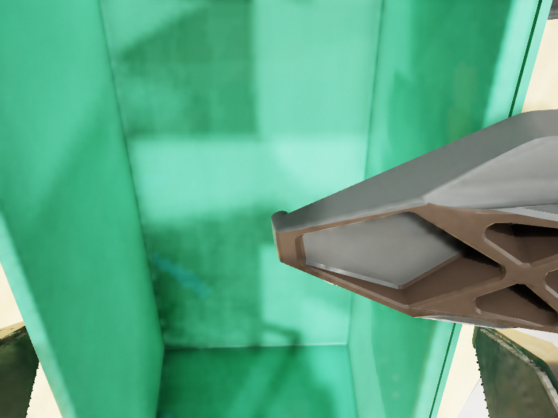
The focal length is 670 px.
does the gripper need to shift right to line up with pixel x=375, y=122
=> Yep.
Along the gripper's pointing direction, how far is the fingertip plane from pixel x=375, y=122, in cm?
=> Around 3.1 centimeters to go.
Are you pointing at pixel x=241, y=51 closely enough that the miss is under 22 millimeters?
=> Nope.
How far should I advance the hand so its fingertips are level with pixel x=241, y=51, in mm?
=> 31 millimeters more.
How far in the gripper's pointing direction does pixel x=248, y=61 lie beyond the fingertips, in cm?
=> 3.2 centimeters in the pointing direction.
